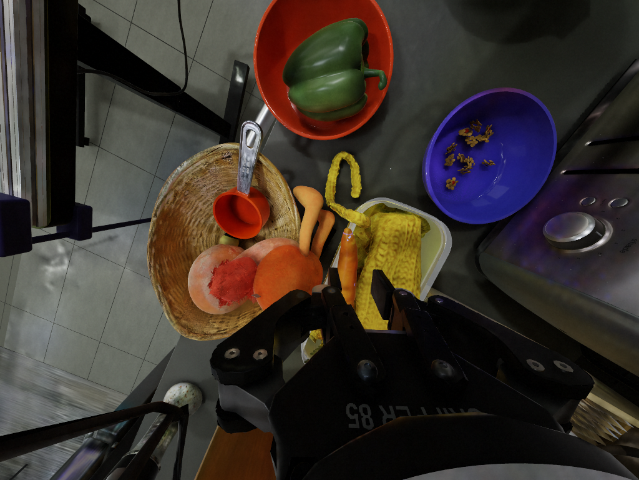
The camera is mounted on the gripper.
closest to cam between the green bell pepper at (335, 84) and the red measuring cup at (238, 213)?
the green bell pepper

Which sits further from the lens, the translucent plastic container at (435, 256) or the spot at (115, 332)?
the spot at (115, 332)

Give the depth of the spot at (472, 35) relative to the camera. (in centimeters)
approximately 23.5 cm

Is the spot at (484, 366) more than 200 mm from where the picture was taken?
no

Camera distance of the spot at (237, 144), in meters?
approximately 0.196 m

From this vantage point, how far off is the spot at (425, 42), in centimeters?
approximately 23.7 cm

